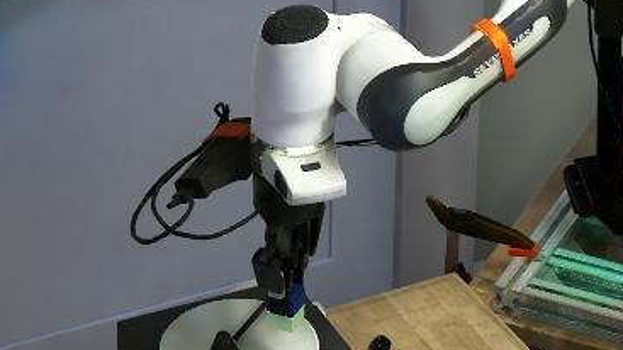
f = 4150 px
Query: The black scoop at (228, 349) further away than the spot at pixel (391, 233)?
Result: nope
Query: What's the range from the camera to the spot at pixel (48, 310), in m? No need to be exact. Leave out the unit.
Result: 6.1
Query: Can you tell if the spot at pixel (291, 318) is closer to the camera than the spot at pixel (80, 306)?
Result: yep
Query: Please compute the straight-line distance between the black scoop at (228, 349) and the spot at pixel (138, 262). Use m. No need to be exact. Leave out the unit.
Result: 1.6
Query: I'd like the distance from the camera to the spot at pixel (124, 128). Use m. No need to be exact. Leave out the unit.
Result: 6.0
Query: In this picture, how far from the camera is the spot at pixel (352, 152), in m? No need to be exact. Leave out the unit.
Result: 6.2
